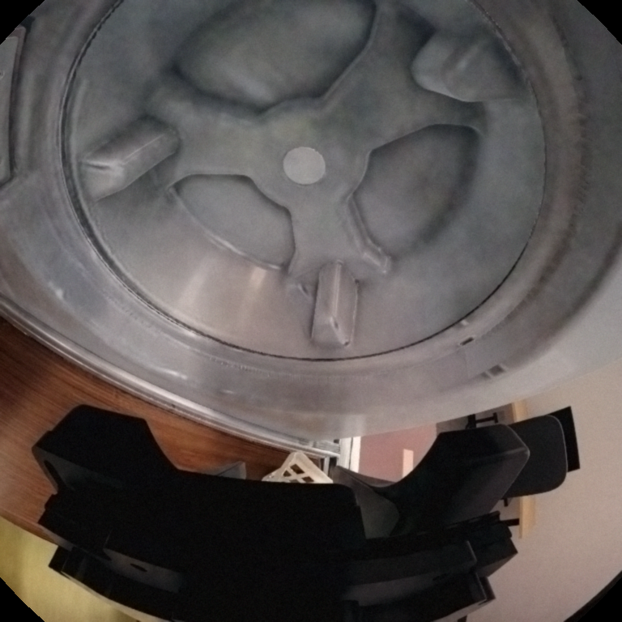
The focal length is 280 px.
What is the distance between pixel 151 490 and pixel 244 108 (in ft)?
0.61

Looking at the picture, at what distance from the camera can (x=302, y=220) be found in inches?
7.46

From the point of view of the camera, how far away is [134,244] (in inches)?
6.35

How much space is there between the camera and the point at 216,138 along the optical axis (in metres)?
0.14

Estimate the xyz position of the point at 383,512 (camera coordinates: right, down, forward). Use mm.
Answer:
(21, 60, 67)

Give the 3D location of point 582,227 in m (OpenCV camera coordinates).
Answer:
(0.103, -0.032, 0.068)

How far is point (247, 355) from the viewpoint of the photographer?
203 millimetres

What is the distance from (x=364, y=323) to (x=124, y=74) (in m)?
0.22

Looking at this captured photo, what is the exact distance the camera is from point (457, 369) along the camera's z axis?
14.9 centimetres

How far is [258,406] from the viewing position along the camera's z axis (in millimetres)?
203

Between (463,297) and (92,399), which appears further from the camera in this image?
(92,399)

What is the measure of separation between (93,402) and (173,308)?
0.431ft

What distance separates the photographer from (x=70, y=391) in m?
0.18

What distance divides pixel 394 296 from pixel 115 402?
0.861 ft

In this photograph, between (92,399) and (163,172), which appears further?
(92,399)

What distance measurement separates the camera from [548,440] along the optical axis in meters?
1.02

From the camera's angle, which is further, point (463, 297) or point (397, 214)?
point (397, 214)
